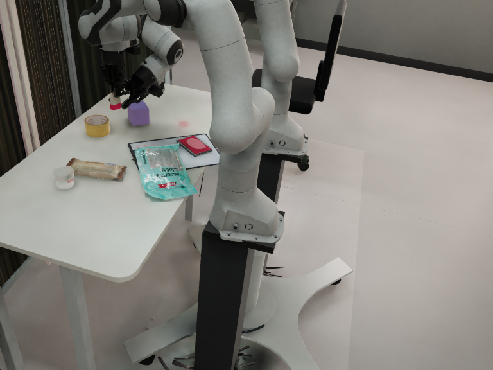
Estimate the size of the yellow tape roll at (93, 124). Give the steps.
True size ≈ 8.7 cm
Opposite edges: (84, 126), (109, 126)
Apparent size = 109 − 84 = 25 px
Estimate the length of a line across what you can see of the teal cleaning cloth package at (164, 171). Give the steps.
True size ≈ 15.5 cm
Opposite edges: (140, 177), (184, 167)
Apparent size = √((184 − 140)² + (177 − 167)²) = 45 px
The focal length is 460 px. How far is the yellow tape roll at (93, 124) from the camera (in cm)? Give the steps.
Distance = focal length × true size / apparent size = 460 × 8.7 / 25 = 160.1 cm
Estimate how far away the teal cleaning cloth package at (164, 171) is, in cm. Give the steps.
Distance = focal length × true size / apparent size = 460 × 15.5 / 45 = 158.4 cm
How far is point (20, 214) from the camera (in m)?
1.31
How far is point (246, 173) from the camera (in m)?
1.21
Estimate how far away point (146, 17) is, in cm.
158.9
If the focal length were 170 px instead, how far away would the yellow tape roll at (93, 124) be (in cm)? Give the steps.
Distance = focal length × true size / apparent size = 170 × 8.7 / 25 = 59.2 cm
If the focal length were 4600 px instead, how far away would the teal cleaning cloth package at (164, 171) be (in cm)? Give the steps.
Distance = focal length × true size / apparent size = 4600 × 15.5 / 45 = 1584.4 cm
